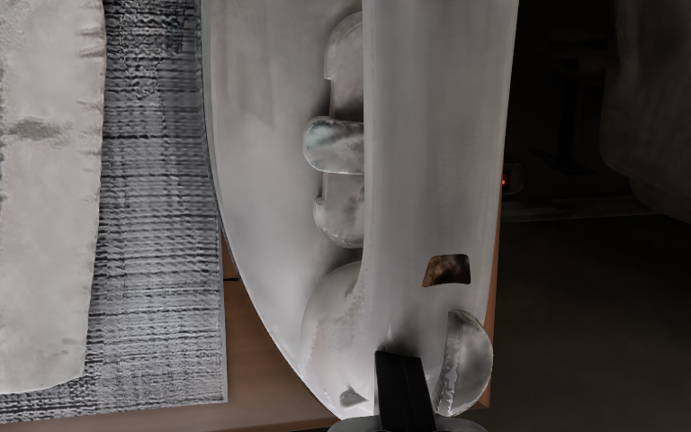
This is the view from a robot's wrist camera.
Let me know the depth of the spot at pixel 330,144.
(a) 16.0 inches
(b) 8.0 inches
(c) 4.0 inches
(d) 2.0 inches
b
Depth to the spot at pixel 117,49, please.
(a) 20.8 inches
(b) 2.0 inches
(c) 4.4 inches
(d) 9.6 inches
d
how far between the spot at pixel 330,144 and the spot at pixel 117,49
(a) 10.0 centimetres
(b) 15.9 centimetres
a
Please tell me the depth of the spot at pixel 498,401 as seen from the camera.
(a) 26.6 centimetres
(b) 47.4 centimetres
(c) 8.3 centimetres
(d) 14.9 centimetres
b
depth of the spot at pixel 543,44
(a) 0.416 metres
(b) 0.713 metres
b
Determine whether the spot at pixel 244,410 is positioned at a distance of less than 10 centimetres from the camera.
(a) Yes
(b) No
b
